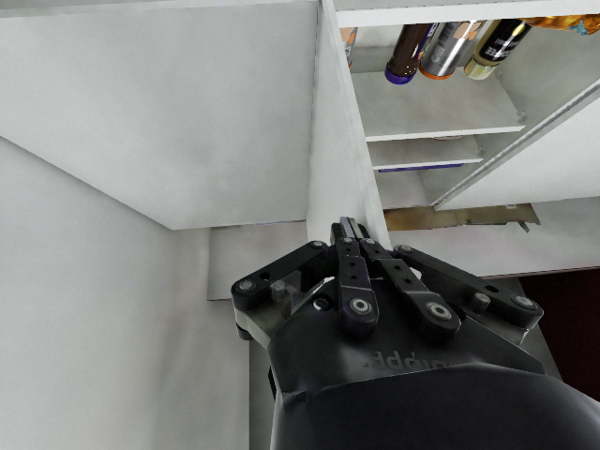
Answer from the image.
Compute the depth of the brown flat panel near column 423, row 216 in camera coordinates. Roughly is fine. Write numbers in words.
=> Thirty-seven inches.
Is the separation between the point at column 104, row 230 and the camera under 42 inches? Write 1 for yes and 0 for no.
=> 1
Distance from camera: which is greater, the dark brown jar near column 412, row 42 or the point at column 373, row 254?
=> The dark brown jar near column 412, row 42.
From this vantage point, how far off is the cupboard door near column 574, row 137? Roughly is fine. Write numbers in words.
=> Twenty-one inches.
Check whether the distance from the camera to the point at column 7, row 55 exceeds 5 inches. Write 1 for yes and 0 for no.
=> 1
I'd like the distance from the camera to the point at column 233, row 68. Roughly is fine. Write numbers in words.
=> Twelve inches.
